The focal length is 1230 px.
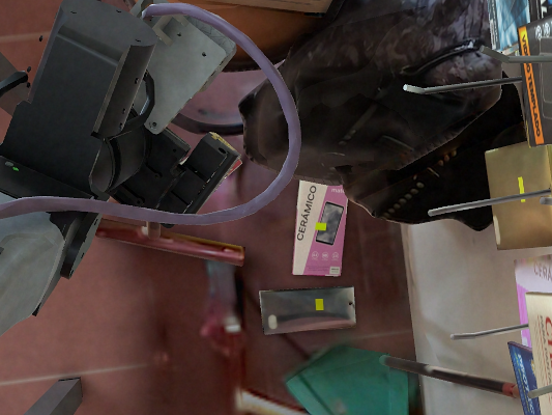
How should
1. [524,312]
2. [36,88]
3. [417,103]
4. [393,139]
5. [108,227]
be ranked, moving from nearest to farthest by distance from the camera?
[36,88] → [524,312] → [417,103] → [393,139] → [108,227]

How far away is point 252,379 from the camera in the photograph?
2.260 meters

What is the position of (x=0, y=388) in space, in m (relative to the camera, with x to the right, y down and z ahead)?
(-0.498, 0.327, 2.227)

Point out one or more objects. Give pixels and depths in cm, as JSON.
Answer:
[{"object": "silver screen protector pack", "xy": [292, 317], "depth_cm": 226.5}, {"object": "dustpan", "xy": [327, 381], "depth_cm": 222.9}]

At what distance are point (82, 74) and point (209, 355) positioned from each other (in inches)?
64.62

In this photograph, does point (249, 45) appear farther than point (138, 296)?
No

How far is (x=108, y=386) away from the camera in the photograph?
2241mm

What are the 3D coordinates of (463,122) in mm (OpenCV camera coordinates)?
(198, -89, 1294)

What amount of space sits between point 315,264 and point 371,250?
0.108 m

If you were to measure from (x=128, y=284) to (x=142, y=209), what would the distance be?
1613 millimetres

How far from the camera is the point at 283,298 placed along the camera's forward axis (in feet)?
7.431

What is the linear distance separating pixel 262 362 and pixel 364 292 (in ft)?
0.751

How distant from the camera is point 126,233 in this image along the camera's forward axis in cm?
219.2

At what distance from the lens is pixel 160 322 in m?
2.252

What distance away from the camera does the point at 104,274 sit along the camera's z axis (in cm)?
224.7

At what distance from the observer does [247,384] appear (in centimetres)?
225.9

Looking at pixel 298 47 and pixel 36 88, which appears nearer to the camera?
pixel 36 88

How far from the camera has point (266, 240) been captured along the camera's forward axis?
2.271 meters
